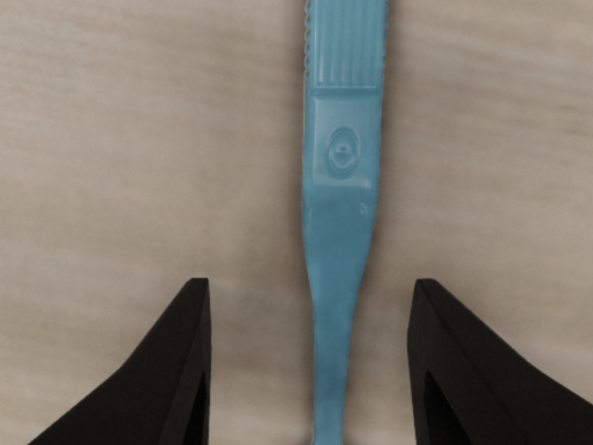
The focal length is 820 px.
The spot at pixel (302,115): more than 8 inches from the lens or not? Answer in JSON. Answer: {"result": false}
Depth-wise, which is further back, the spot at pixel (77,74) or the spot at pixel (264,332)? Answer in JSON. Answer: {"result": "spot at pixel (264,332)"}
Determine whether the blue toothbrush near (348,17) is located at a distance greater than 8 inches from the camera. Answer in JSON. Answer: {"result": false}
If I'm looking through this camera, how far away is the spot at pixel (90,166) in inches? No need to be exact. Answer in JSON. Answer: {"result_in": 5}
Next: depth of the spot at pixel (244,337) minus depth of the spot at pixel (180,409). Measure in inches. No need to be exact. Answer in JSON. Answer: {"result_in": 2}
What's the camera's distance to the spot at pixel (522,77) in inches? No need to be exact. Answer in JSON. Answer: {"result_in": 5}
